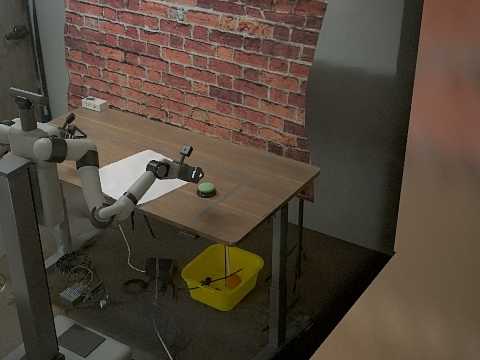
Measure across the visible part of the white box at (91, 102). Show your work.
Physical size ≈ 15.6 cm
Endpoints: (82, 100), (108, 107)
Apparent size = √((108 − 82)² + (107 − 100)²) = 27 px
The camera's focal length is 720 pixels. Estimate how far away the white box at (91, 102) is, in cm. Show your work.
Depth = focal length × physical size / apparent size = 720 × 15.6 / 27 = 416.0 cm
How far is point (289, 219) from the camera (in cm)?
448.1
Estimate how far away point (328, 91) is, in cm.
392.9
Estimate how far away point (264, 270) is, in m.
4.061
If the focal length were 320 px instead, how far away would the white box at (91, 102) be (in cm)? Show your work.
Depth = focal length × physical size / apparent size = 320 × 15.6 / 27 = 184.9 cm
